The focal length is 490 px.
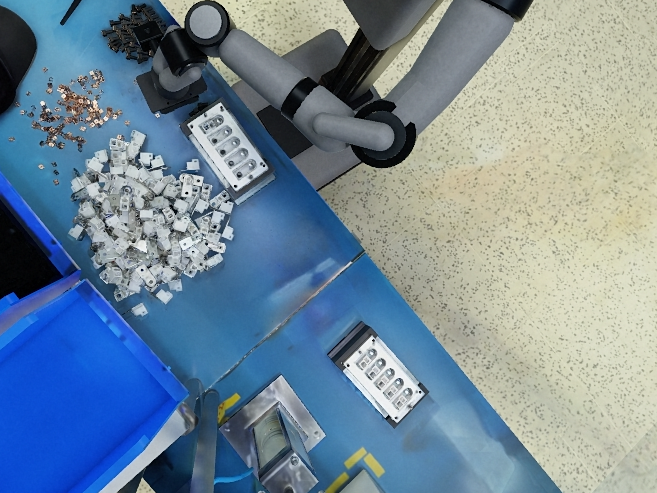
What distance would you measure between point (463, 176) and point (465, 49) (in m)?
1.52

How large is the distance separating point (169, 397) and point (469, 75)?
23.62 inches

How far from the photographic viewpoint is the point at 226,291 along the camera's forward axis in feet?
3.21

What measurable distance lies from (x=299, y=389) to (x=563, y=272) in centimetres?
153.8

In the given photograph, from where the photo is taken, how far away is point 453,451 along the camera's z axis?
1.07 m

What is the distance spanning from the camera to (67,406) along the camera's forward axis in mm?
684

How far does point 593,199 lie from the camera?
216.1cm

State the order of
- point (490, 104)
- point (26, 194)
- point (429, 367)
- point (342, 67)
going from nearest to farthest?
point (26, 194)
point (429, 367)
point (342, 67)
point (490, 104)

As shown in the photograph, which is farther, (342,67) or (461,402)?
(342,67)

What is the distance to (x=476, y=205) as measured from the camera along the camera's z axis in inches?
80.70

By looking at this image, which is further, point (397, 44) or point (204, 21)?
point (397, 44)

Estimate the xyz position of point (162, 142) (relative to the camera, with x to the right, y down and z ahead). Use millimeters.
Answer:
(-336, -210, 959)

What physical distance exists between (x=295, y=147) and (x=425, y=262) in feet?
2.36

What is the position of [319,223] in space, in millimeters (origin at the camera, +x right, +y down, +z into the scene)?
(-20, -49, 1022)

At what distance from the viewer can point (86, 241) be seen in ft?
3.04

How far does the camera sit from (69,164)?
3.025 feet

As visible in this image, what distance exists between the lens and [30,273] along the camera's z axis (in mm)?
611
